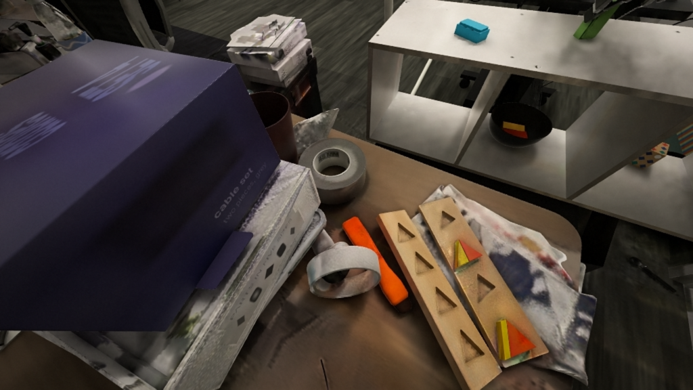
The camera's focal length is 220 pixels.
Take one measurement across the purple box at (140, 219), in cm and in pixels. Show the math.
Real span ≈ 20.7 cm
Opposite edges: (140, 46), (140, 331)
Span in pixels = 331 − 46 = 285 px
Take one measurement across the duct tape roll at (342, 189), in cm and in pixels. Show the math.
Real span ≈ 11.9 cm
Opposite edges: (319, 140), (354, 196)
Span in pixels = √((354 − 319)² + (196 − 140)²) = 66 px
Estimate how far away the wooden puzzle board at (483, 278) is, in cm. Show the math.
Real span ≈ 5.8 cm
Opposite edges: (461, 293), (497, 270)
Span in pixels = √((497 − 461)² + (293 − 270)²) = 43 px
Depth = focal length × real span / span in pixels = 220 × 5.8 / 43 = 29.7 cm
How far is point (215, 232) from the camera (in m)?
0.185
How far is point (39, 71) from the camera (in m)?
0.167
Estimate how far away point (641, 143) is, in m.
0.451
